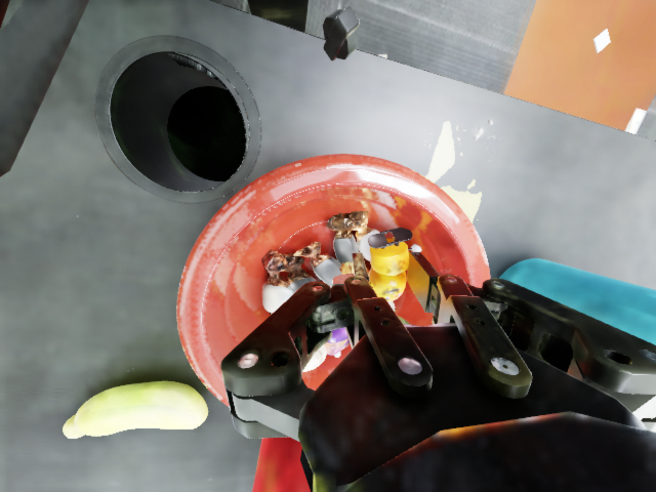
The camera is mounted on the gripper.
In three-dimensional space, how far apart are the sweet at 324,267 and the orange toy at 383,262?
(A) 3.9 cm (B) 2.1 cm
A
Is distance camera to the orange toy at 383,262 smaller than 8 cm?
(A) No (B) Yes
A
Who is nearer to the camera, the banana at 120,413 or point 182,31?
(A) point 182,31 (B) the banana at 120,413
A
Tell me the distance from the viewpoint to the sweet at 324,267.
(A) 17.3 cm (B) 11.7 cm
A
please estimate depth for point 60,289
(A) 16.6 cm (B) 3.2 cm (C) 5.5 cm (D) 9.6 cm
A
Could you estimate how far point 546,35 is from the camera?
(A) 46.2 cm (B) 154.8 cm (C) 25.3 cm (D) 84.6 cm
D
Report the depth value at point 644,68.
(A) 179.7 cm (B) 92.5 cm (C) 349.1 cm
B
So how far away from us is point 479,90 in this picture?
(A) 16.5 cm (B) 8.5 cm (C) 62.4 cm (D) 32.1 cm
A
